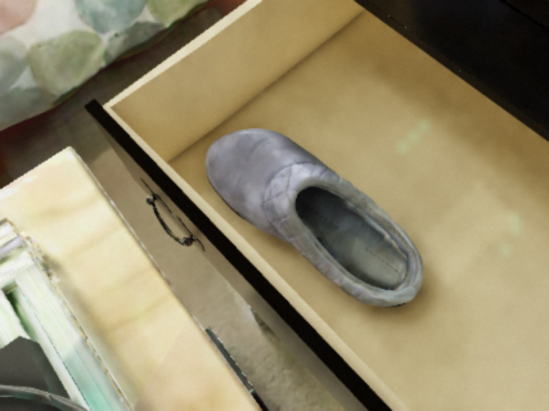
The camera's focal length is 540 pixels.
Query: Checking: how far is the grey slipper @ (268, 162) from my camera right now, in cm? Tell me briefly.
Result: The depth of the grey slipper @ (268, 162) is 53.8 centimetres.
Query: Of the point at (540, 222) and the point at (504, 28), which lies nearer to the camera? Answer in a sentence.
Result: Weighing the point at (540, 222) against the point at (504, 28) for camera distance, the nearer is the point at (504, 28).
Query: Which is closer: the point at (453, 388), the point at (397, 63)? Answer in a sentence.
Result: Of the two, the point at (453, 388) and the point at (397, 63), the one nearest the camera is the point at (453, 388).
Query: In the actual world, the point at (504, 28) is how far from the grey slipper @ (268, 162), in cm? Answer in a sentence.
Result: The straight-line distance between the point at (504, 28) and the grey slipper @ (268, 162) is 24.0 centimetres.
Query: Depth estimate for the point at (327, 297), please. [cm] Answer in a sentence.
Result: Relative to the camera, the point at (327, 297) sits at a depth of 55.3 centimetres.
Query: Measure the point at (495, 302) to the point at (397, 63), straight line. [cm] Answer in a sentence.
Result: A string stretched from the point at (495, 302) to the point at (397, 63) would measure 30.7 centimetres.
Query: What's the length of the vector from the point at (453, 388) to the point at (327, 297), in cm? Answer in a sentence.
Result: In the real scene, the point at (453, 388) and the point at (327, 297) are separated by 14.5 centimetres, point to point.
Query: From the camera, how far is the point at (171, 78), in cm? Tell me briefly.
Result: The point at (171, 78) is at a depth of 53.4 centimetres.
